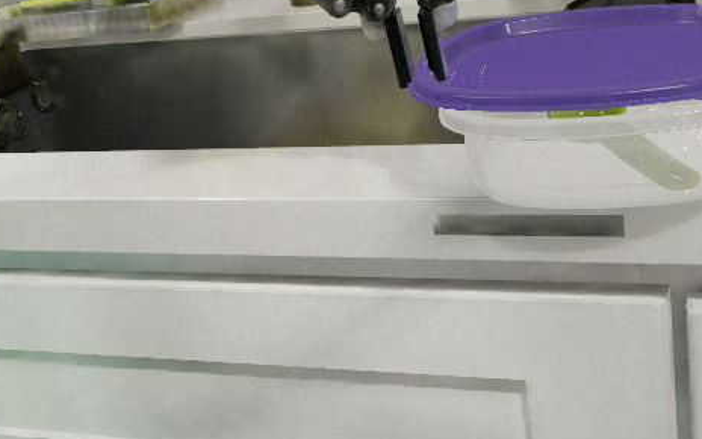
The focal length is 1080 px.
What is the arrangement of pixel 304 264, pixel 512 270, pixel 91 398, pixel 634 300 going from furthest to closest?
pixel 91 398 → pixel 304 264 → pixel 512 270 → pixel 634 300

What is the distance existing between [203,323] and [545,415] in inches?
8.42

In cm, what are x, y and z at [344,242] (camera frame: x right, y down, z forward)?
(-0.4, 1.3, 59.4)

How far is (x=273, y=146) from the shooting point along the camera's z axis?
116.1cm

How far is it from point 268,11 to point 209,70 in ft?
0.294

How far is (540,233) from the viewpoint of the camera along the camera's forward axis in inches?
21.51

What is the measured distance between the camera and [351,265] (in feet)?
2.094

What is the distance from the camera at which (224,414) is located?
2.304 ft

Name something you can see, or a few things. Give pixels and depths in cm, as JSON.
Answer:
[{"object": "sponge tray", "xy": [176, 3], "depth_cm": 116.6}, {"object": "steel wool", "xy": [2, 117], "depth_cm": 114.5}, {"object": "purple lid", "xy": [530, 73], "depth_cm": 53.8}]

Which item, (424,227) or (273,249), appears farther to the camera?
(273,249)

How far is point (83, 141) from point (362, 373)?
2.319ft

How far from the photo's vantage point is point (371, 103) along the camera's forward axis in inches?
43.19

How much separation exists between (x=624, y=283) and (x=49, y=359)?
393 mm

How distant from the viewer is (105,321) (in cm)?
69.6

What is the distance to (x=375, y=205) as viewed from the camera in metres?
0.577

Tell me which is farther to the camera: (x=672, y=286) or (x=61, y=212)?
(x=61, y=212)

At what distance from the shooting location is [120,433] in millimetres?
745

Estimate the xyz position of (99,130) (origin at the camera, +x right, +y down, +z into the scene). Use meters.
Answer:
(-0.287, -0.101, 1.241)
